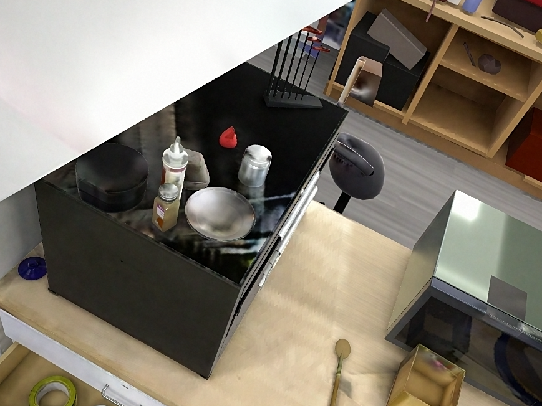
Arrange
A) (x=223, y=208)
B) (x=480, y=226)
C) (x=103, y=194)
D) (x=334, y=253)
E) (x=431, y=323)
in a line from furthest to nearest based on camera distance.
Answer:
(x=334, y=253) > (x=480, y=226) > (x=431, y=323) > (x=223, y=208) > (x=103, y=194)

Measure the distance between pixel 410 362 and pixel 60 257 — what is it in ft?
2.874

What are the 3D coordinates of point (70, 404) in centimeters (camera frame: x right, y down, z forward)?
(-52.7, 53.1, 136.8)

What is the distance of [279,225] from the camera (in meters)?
1.073

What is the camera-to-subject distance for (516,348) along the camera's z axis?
1.222m

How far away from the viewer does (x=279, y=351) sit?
133.3cm

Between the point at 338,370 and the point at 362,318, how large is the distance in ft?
0.626

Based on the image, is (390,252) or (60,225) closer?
(60,225)

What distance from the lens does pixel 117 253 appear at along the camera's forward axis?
103.9cm

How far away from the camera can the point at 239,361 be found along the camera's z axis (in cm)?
128.9

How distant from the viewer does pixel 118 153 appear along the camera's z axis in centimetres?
100.1

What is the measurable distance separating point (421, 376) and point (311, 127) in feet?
2.378

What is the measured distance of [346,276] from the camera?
5.078 feet

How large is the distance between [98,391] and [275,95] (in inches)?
37.59

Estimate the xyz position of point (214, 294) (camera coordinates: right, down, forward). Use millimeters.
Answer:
(-108, 174, 986)

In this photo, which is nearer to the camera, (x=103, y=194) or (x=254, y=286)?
(x=103, y=194)

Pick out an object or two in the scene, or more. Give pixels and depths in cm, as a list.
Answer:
- black round container (120, 167): 97.9 cm
- round silver dish (221, 216): 102.9 cm
- silver cylindrical container (255, 175): 108.9 cm
- open golden-brown box (431, 386): 136.9 cm

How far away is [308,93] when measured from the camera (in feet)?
4.613
